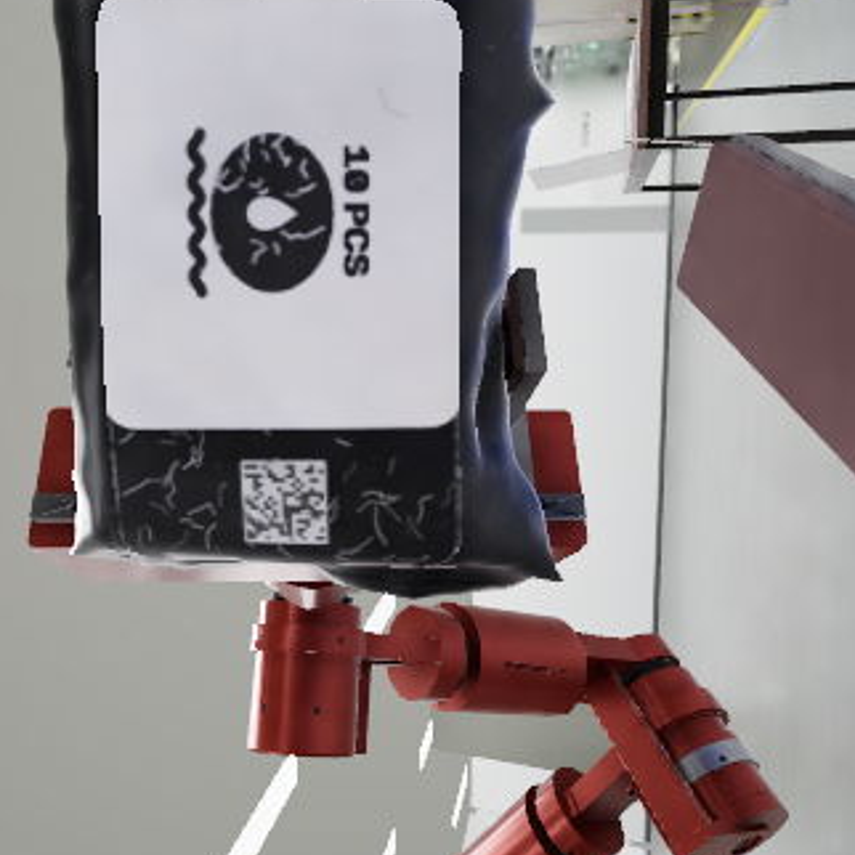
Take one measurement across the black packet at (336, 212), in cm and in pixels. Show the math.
Real size ≈ 6.8 cm
Edges: (66, 211), (512, 214)
Size in pixels = √((512 - 66)² + (214 - 211)²) = 446 px
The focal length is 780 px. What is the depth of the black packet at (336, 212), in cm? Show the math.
Depth = focal length · real size / size in pixels = 780 · 6.8 / 446 = 11.9 cm
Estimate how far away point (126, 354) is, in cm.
11.7
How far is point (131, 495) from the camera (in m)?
0.121
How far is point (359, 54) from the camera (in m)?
0.115
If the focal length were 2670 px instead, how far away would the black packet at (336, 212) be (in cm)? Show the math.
Depth = focal length · real size / size in pixels = 2670 · 6.8 / 446 = 40.7 cm
